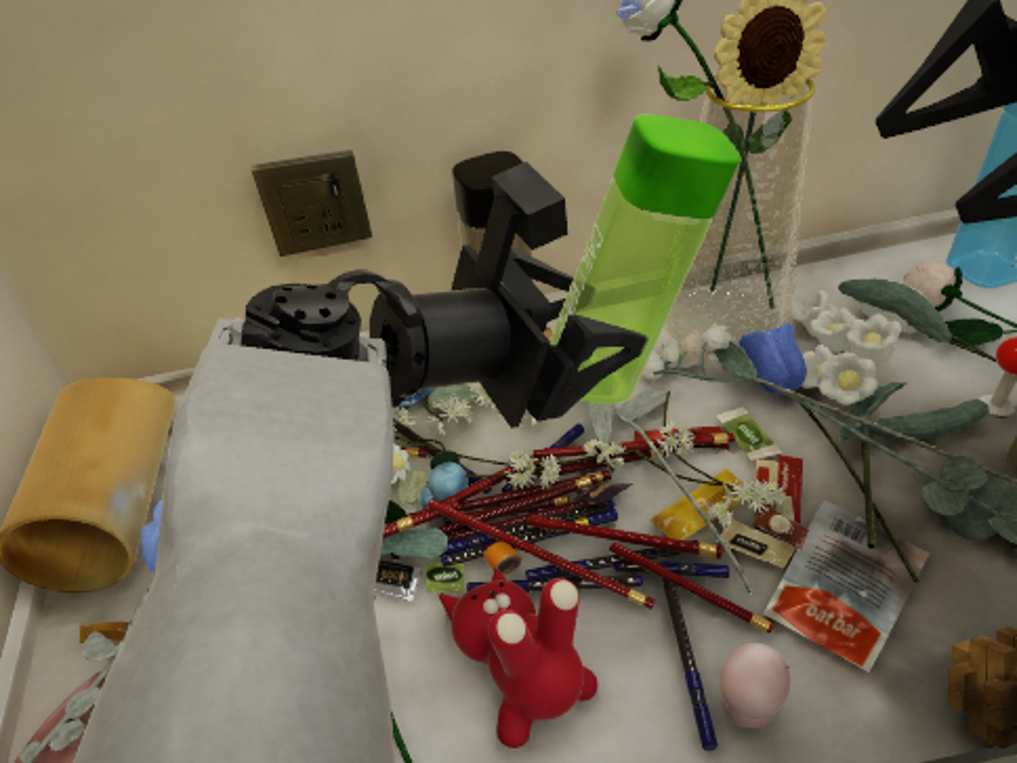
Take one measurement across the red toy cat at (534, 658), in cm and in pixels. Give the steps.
Physical size: about 11.2 cm
Edge pixels: (495, 569), (560, 715)
Size in pixels = sqrt((560 - 495)^2 + (715 - 569)^2) = 160 px
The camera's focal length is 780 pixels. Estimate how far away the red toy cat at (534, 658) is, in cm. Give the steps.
Depth = focal length * physical size / size in pixels = 780 * 11.2 / 160 = 54.6 cm
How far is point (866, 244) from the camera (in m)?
0.797
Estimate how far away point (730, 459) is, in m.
0.630
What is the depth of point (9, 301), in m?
0.694
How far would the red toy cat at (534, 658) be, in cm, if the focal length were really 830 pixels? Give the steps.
Depth = focal length * physical size / size in pixels = 830 * 11.2 / 160 = 58.1 cm
